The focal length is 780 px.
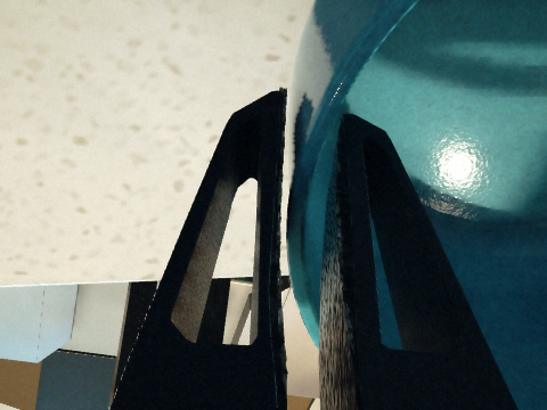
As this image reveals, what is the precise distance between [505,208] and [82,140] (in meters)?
0.114

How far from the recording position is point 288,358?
113.3cm

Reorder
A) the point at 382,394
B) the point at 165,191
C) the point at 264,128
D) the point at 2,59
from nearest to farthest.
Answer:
the point at 382,394 → the point at 264,128 → the point at 2,59 → the point at 165,191

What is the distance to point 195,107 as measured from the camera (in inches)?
8.44

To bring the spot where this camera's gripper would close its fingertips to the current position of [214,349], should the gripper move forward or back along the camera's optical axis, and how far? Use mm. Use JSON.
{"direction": "back", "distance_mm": 47}

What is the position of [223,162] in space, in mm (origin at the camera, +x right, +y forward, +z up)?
(-7, 105, 6)

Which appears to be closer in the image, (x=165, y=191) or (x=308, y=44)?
(x=308, y=44)

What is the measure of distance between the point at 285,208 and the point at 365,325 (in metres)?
0.155

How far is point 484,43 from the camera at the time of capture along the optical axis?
0.498 ft

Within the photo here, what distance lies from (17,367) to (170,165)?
101.2 centimetres

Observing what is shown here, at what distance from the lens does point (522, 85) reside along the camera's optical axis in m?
0.158

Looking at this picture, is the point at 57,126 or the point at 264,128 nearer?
the point at 264,128

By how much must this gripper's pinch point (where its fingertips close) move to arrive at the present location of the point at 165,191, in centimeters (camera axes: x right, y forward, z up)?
(-3.6, 10.4, -0.5)

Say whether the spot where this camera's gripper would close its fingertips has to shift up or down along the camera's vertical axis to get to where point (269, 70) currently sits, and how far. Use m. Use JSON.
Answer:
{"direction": "up", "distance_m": 0.027}

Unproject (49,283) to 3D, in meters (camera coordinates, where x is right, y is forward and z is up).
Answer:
(-0.071, 0.248, -0.025)

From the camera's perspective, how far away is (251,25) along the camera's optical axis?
0.201 m

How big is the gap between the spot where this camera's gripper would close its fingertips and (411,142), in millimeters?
45

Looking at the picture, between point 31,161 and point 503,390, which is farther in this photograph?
point 31,161

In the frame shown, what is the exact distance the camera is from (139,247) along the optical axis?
0.795 feet

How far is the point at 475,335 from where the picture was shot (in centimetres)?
8.3

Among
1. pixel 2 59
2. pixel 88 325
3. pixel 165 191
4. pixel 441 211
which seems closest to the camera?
pixel 441 211

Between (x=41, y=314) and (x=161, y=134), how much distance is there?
2.927 ft

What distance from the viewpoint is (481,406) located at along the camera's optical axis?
0.076 meters

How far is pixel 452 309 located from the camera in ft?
0.284

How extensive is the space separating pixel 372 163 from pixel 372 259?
2.7cm

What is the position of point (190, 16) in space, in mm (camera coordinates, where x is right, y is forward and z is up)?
(-21, 198, 48)

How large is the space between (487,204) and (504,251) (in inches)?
0.48
